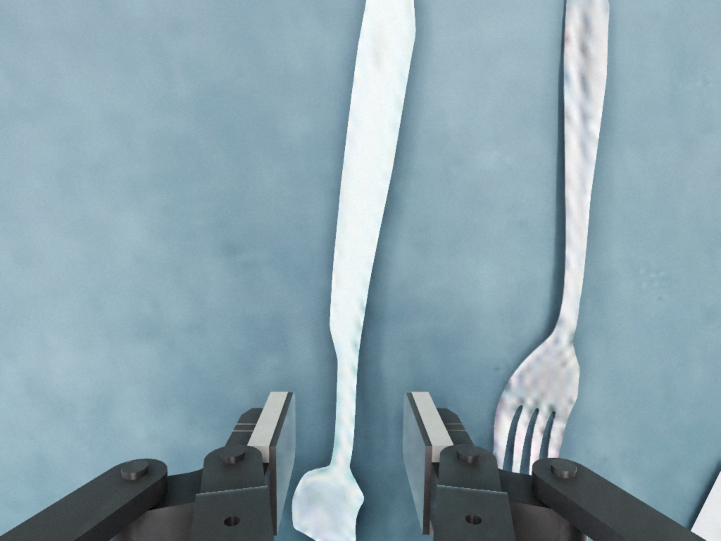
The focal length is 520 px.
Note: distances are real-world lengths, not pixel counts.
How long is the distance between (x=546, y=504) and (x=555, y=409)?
0.095 metres

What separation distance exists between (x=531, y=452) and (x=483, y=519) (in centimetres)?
11.8

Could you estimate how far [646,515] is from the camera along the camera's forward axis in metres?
0.092

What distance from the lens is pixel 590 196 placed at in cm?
17.4

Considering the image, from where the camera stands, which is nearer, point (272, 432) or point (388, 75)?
point (272, 432)

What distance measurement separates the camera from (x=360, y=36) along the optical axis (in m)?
0.168

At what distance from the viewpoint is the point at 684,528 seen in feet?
0.289

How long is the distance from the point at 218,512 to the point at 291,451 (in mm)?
65

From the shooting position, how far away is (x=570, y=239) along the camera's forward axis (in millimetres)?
174

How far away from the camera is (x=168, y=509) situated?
0.331 feet

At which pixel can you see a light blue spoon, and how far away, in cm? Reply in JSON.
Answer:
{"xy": [378, 113], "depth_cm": 17.1}

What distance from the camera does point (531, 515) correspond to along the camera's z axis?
0.339 ft

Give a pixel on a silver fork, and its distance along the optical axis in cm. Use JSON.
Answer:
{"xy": [584, 94], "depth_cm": 17.2}

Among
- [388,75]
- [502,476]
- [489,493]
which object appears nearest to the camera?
[489,493]

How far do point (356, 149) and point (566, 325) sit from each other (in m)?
0.093

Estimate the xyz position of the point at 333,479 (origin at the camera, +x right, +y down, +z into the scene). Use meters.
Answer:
(-0.010, 0.074, 0.185)

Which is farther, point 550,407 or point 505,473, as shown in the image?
point 550,407

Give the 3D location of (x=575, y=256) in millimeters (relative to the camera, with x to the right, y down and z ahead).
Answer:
(72, -5, 174)

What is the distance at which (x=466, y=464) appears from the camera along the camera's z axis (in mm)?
109
